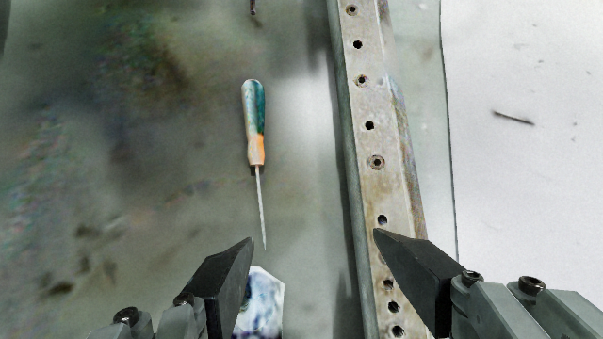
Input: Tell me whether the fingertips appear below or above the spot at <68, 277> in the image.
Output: above
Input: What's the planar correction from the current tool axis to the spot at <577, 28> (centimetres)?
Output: right 25.6 centimetres and up 15.6 centimetres
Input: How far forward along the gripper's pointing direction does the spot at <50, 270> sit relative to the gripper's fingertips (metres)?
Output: 0.050 metres
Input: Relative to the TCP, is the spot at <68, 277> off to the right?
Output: no
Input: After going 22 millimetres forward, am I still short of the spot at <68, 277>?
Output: yes
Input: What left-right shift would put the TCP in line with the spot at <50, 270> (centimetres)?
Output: left 19.8 centimetres
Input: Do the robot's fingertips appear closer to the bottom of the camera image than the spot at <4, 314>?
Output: no
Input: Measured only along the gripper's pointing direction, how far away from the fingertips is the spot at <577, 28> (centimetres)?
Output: 10.6 centimetres
